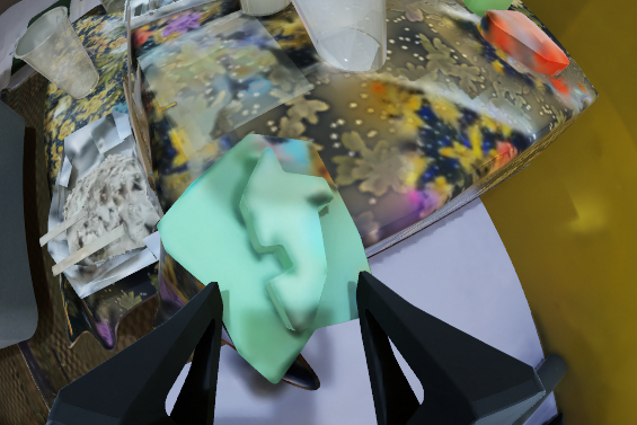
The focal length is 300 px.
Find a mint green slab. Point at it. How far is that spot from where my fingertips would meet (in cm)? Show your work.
Where the fingertips would meet: at (288, 289), depth ≈ 11.5 cm
Mint green slab: at (261, 221), depth ≈ 12.6 cm
Forward = object depth - fingertip depth = 12.6 - 11.5 = 1.1 cm
Right of the fingertips ≈ -1.2 cm
Down from the fingertips ≈ -2.7 cm
Distance = √(forward² + right² + down²) = √(1.1² + (-1.2)² + (-2.7)²) = 3.2 cm
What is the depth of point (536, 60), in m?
0.163
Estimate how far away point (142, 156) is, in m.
0.179
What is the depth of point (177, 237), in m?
0.142
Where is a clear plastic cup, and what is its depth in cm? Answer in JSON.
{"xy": [71, 64], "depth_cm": 25.8}
